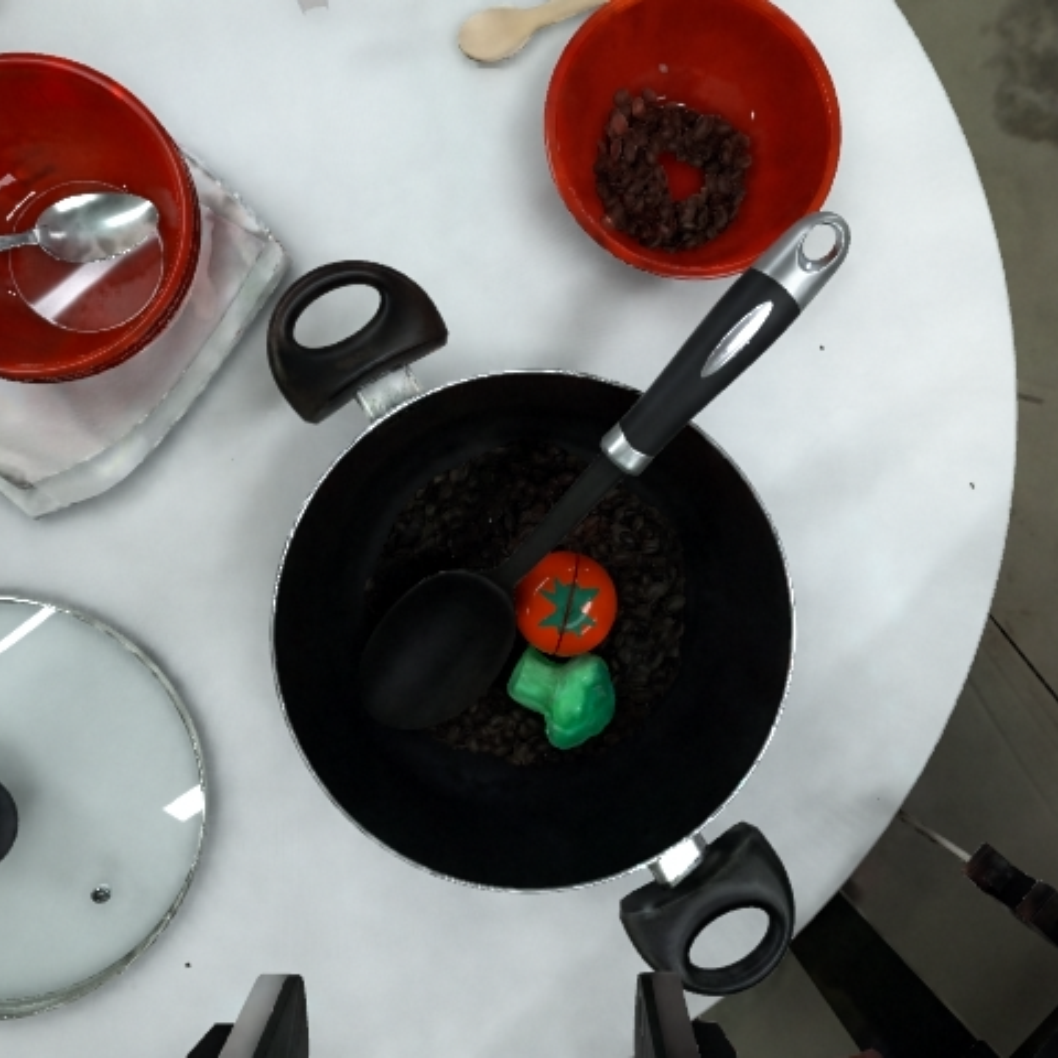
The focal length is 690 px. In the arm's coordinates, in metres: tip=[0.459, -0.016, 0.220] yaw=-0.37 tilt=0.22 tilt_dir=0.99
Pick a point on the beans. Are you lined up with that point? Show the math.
Beans: at (638, 655)
Spot straight below the gripper: (486, 664)
Offset right in the image ≈ 0.092 m
Offset up in the image ≈ 0.001 m
Image right, in the arm's axes = (cos(yaw), sin(yaw)) = (cos(-0.37), sin(-0.37)) = (0.932, -0.362)
Image up, in the arm's axes = (-sin(yaw), cos(yaw)) = (0.362, 0.932)
Move = offset right × image right + offset up × image up = 0.092 × (0.932, -0.362) + 0.001 × (0.362, 0.932) = (0.086, -0.032) m
Target = tip + move = (0.459, -0.016) + (0.086, -0.032) = (0.545, -0.048) m
Distance to move = √(0.086² + (-0.032)²) = 0.092 m
Lined up (within 0.02 m)? 0.092 ≥ 0.02, so no
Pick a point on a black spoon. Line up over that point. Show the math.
Black spoon: at (479, 620)
Spot straight below the gripper: (486, 664)
Offset right in the image ≈ -0.004 m
Offset up in the image ≈ 0.024 m
Image right, in the arm's axes = (cos(yaw), sin(yaw)) = (cos(-0.37), sin(-0.37)) = (0.932, -0.362)
Image up, in the arm's axes = (-sin(yaw), cos(yaw)) = (0.362, 0.932)
Move = offset right × image right + offset up × image up = -0.004 × (0.932, -0.362) + 0.024 × (0.362, 0.932) = (0.005, 0.024) m
Target = tip + move = (0.459, -0.016) + (0.005, 0.024) = (0.464, 0.008) m
Distance to move = √(0.005² + 0.024²) = 0.025 m
Already lined up (within 0.02 m)? 0.025 ≥ 0.02, so no
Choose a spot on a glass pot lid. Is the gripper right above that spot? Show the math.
Glass pot lid: at (7, 790)
Spot straight below the gripper: (486, 664)
Offset right in the image ≈ -0.264 m
Offset up in the image ≈ -0.067 m
Image right, in the arm's axes = (cos(yaw), sin(yaw)) = (cos(-0.37), sin(-0.37)) = (0.932, -0.362)
Image up, in the arm's axes = (-sin(yaw), cos(yaw)) = (0.362, 0.932)
Move = offset right × image right + offset up × image up = -0.264 × (0.932, -0.362) + (-0.067) × (0.362, 0.932) = (-0.270, 0.033) m
Target = tip + move = (0.459, -0.016) + (-0.270, 0.033) = (0.189, 0.017) m
Distance to move = √((-0.270)² + 0.033²) = 0.272 m
Lined up (within 0.02 m)? 0.272 ≥ 0.02, so no
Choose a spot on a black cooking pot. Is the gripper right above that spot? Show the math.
Black cooking pot: at (605, 812)
Spot straight below the gripper: (486, 664)
Offset right in the image ≈ 0.065 m
Offset up in the image ≈ -0.078 m
Image right, in the arm's axes = (cos(yaw), sin(yaw)) = (cos(-0.37), sin(-0.37)) = (0.932, -0.362)
Image up, in the arm's axes = (-sin(yaw), cos(yaw)) = (0.362, 0.932)
Move = offset right × image right + offset up × image up = 0.065 × (0.932, -0.362) + (-0.078) × (0.362, 0.932) = (0.032, -0.096) m
Target = tip + move = (0.459, -0.016) + (0.032, -0.096) = (0.491, -0.112) m
Distance to move = √(0.032² + (-0.096)²) = 0.101 m
Lined up (within 0.02 m)? 0.101 ≥ 0.02, so no
